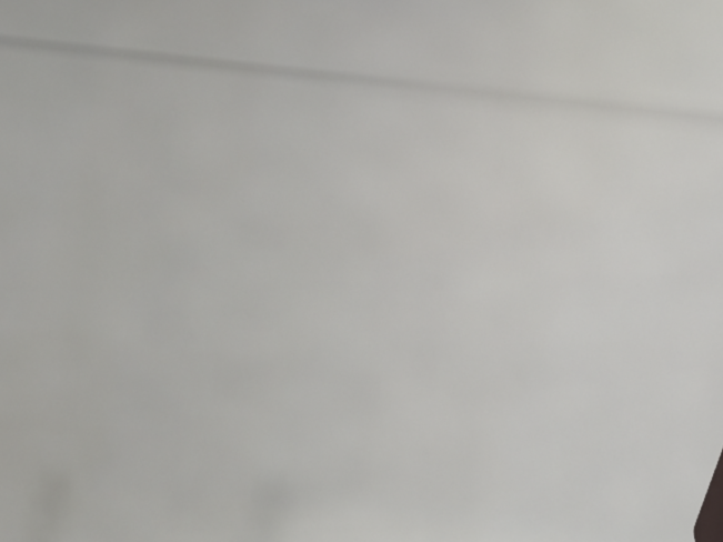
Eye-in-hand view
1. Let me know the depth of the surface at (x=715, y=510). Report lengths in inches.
4.5 inches
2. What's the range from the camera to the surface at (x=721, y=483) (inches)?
4.4 inches
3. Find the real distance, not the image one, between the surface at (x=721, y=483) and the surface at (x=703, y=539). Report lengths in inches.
0.4 inches
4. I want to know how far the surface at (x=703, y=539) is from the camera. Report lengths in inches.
4.7 inches
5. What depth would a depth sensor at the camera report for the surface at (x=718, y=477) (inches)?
4.5 inches
